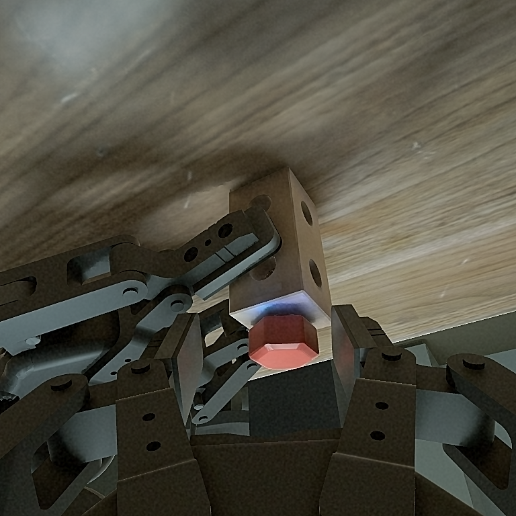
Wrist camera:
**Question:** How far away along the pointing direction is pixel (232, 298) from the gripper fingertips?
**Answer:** about 0.3 inches

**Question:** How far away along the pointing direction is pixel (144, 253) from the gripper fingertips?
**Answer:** about 0.5 inches

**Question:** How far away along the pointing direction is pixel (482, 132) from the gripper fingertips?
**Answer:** about 1.5 inches

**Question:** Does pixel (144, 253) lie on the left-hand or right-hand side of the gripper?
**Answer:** left

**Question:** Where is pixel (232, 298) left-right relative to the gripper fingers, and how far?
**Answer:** 0.5 inches to the left

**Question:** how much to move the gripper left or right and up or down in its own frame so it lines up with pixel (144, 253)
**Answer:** 1.8 inches to the left, 1.1 inches up

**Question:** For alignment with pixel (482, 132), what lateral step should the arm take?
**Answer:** 3.4 inches to the right

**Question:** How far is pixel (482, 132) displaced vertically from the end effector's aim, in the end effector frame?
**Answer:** 2.8 inches up

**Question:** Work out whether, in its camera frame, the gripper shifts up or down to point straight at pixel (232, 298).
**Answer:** up

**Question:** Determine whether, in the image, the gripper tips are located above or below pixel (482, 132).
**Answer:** below

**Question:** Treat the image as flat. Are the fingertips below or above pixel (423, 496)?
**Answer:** above

